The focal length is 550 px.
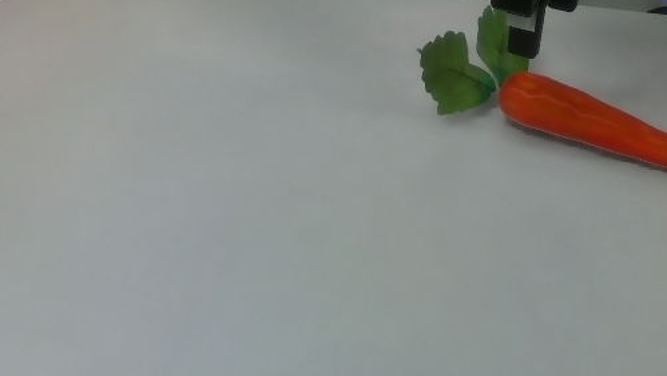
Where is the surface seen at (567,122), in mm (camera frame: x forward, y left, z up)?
(437, -189, 52)

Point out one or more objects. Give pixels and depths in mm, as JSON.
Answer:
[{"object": "carrot", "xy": [535, 109], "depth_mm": 447}]

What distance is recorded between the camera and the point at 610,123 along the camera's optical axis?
0.42 m

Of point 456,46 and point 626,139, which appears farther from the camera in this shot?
point 456,46

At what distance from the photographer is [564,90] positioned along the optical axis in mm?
442

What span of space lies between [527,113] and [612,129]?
6.7cm

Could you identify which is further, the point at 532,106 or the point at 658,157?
the point at 532,106

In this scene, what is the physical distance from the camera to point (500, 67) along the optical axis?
492mm

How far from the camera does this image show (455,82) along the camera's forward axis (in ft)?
1.56

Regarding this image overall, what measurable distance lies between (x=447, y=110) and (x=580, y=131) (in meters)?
0.11

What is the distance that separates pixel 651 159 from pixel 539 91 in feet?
0.33

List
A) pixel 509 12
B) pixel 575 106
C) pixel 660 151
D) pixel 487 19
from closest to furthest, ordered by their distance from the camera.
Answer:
pixel 509 12
pixel 660 151
pixel 575 106
pixel 487 19

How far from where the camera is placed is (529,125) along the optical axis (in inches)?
18.15

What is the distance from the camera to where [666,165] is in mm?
410

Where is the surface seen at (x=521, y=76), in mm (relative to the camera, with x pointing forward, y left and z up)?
(458, -158, 92)

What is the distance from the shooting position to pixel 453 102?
1.575ft

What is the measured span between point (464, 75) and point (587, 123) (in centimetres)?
11.1

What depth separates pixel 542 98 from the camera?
44.4 cm
